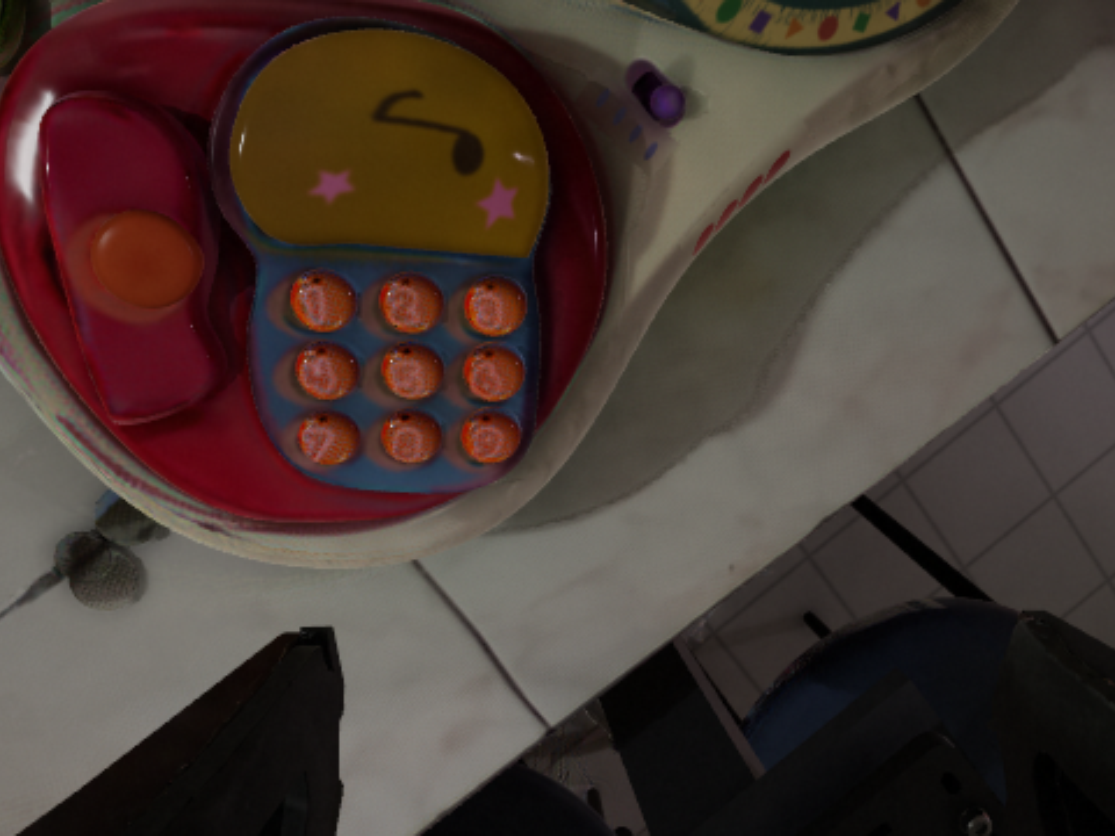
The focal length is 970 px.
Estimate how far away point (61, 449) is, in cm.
33.0
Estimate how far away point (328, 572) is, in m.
0.355
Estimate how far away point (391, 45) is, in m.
0.222
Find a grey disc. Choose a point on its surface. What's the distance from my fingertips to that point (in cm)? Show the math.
Where the fingertips would meet: pixel (664, 668), depth ≈ 10.1 cm
Grey disc: pixel (87, 565), depth ≈ 33.4 cm
Ahead = object depth - fingertip depth = 33.4 - 10.1 = 23.3 cm
Right of the fingertips ≈ -18.6 cm
Down from the fingertips ≈ 2.5 cm
Distance = √(ahead² + right² + down²) = √(23.3² + (-18.6)² + 2.5²) = 29.9 cm
